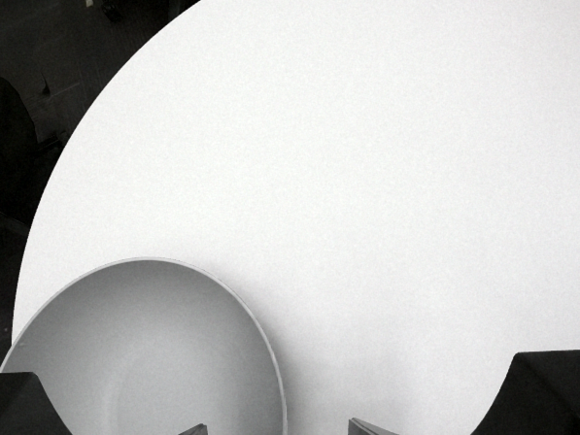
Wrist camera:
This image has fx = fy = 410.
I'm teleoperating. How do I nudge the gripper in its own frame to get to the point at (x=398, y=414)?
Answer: Move 76 mm to the right, 76 mm down and 74 mm forward.
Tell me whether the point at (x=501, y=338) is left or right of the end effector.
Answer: Confirmed: right.
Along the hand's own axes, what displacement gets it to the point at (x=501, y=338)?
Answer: The hand-frame displacement from the fingertips to the point at (x=501, y=338) is 139 mm to the right, 35 mm down and 91 mm forward.
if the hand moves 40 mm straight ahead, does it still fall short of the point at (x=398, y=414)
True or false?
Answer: true
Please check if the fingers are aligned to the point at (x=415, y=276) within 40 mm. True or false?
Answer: false
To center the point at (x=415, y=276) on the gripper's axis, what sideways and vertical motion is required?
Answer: To center the point at (x=415, y=276) on the tool axis, the gripper moves 95 mm to the right and 12 mm down.
